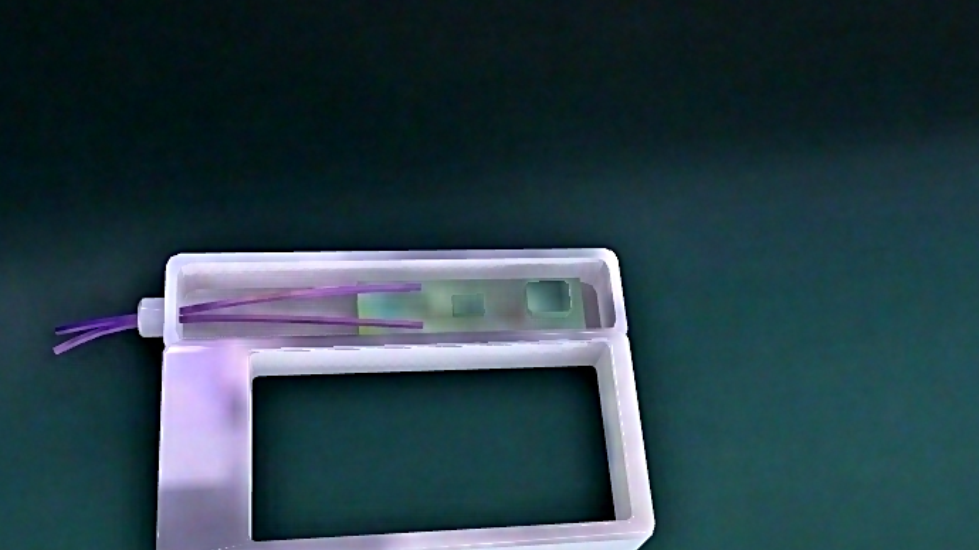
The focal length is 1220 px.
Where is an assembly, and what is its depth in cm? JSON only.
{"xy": [222, 326], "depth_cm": 23.3}
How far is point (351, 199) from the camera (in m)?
0.254
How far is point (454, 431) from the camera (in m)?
0.235
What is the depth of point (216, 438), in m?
0.212
